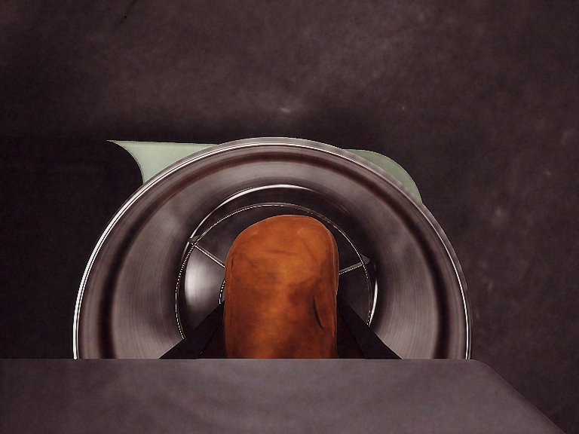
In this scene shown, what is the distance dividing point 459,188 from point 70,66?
33.4 centimetres

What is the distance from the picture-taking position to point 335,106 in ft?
0.883

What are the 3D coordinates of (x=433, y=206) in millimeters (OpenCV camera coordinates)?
(120, -8, 272)

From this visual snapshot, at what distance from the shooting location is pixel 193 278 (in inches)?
8.31

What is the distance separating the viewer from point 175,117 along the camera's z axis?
26.7cm

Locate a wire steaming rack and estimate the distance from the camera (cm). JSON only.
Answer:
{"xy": [197, 240], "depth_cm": 18.0}

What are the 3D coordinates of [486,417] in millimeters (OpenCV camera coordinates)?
(11, 12, 19)

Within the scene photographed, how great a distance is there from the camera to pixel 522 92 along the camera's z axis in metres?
0.271

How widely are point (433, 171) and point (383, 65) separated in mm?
96

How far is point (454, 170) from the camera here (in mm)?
272

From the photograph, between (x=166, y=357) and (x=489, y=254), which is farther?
(x=489, y=254)

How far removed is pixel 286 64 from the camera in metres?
0.268

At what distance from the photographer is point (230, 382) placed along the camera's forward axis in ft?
0.074

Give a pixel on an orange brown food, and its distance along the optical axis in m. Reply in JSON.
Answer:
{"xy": [271, 288], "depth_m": 0.119}

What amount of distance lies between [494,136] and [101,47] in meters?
0.330

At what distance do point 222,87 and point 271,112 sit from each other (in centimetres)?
4.5

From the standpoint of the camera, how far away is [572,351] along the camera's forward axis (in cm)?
27.7

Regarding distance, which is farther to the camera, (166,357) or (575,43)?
(575,43)

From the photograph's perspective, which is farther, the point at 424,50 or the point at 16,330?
the point at 424,50
